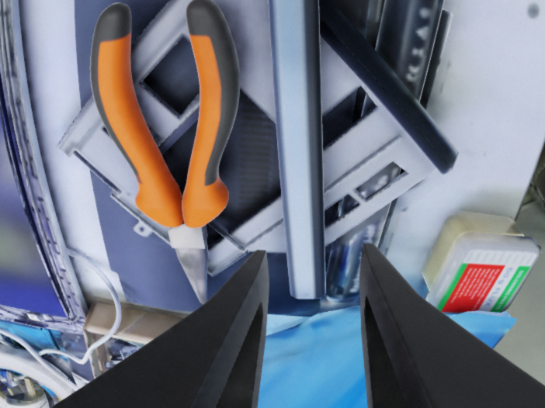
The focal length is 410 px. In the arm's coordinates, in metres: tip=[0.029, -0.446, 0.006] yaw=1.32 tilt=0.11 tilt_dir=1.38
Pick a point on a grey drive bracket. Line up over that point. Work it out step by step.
Grey drive bracket: pixel (376, 147)
Spot straight below the gripper: (301, 167)
Gap right in the picture ≈ 0.034 m
Gap up in the picture ≈ -0.001 m
Picture right, in the arm's axes = (cos(yaw), sin(yaw)) = (cos(1.32), sin(1.32)) = (0.248, 0.969)
Picture up, in the arm's axes = (-sin(yaw), cos(yaw)) = (-0.969, 0.248)
Move = gap right * picture right + gap up * picture up = 0.034 * (0.248, 0.969) + (-0.001) * (-0.969, 0.248) = (0.009, 0.033) m
Target = tip + move = (0.029, -0.446) + (0.009, 0.033) = (0.038, -0.413) m
Distance to move = sqrt(0.009^2 + 0.033^2) = 0.034 m
Lined up already (within 0.02 m)? 0.034 >= 0.02, so no
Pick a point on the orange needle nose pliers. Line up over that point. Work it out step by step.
Orange needle nose pliers: pixel (108, 81)
Spot straight below the gripper: (301, 167)
Gap right in the picture ≈ -0.073 m
Gap up in the picture ≈ 0.039 m
Picture right, in the arm's axes = (cos(yaw), sin(yaw)) = (cos(1.32), sin(1.32)) = (0.248, 0.969)
Picture up, in the arm's axes = (-sin(yaw), cos(yaw)) = (-0.969, 0.248)
Move = gap right * picture right + gap up * picture up = -0.073 * (0.248, 0.969) + 0.039 * (-0.969, 0.248) = (-0.056, -0.061) m
Target = tip + move = (0.029, -0.446) + (-0.056, -0.061) = (-0.027, -0.507) m
Distance to move = sqrt((-0.056)^2 + (-0.061)^2) = 0.083 m
Lined up already (within 0.02 m)? 0.083 >= 0.02, so no
